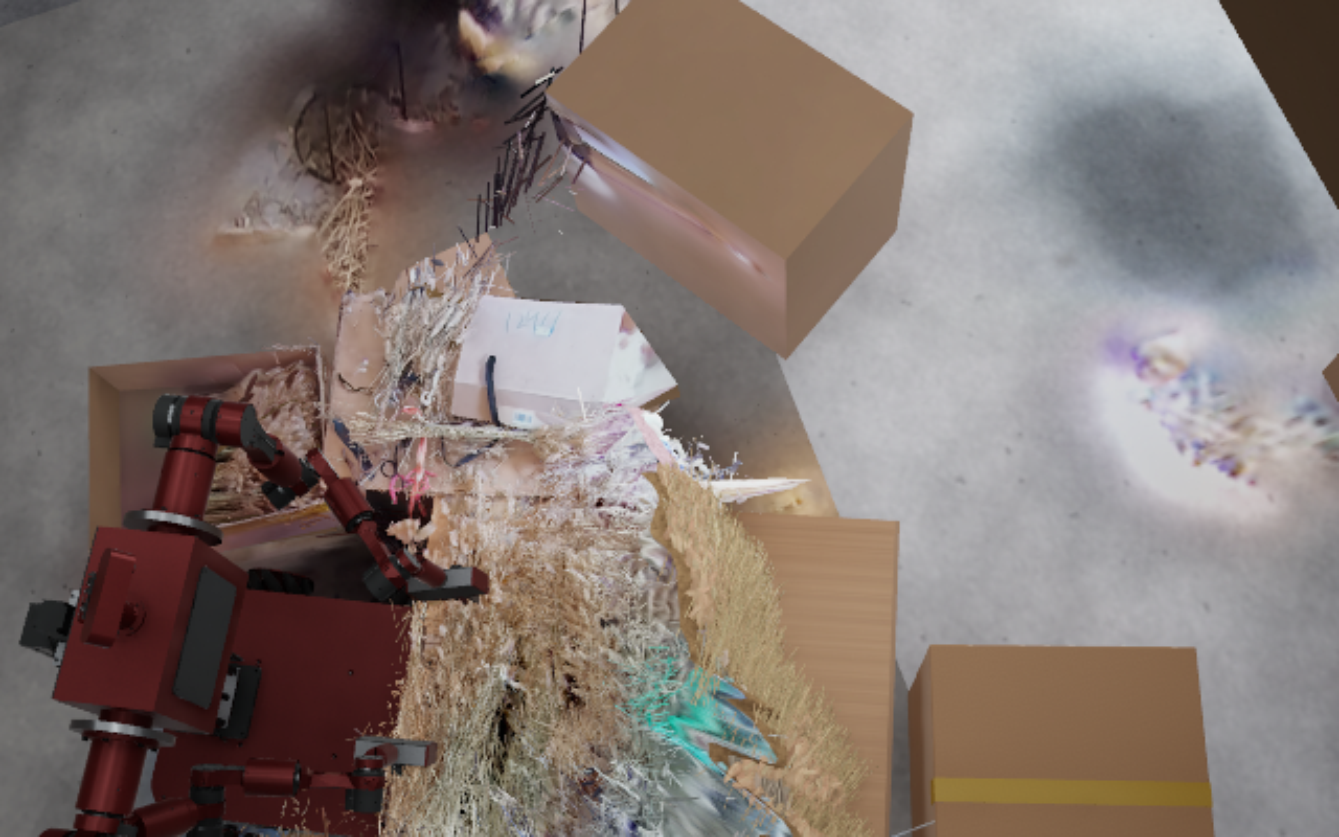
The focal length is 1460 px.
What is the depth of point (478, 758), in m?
3.10
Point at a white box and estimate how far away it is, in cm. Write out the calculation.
Pixel: (530, 356)
Endpoints: (559, 409), (567, 301)
Apparent size = sqrt((567 - 559)^2 + (409 - 301)^2) = 108 px
True size: about 26.4 cm
Depth = focal length * true size / apparent size = 1460 * 26.4 / 108 = 356.9 cm
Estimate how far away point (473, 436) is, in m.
3.41
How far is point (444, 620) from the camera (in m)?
3.27
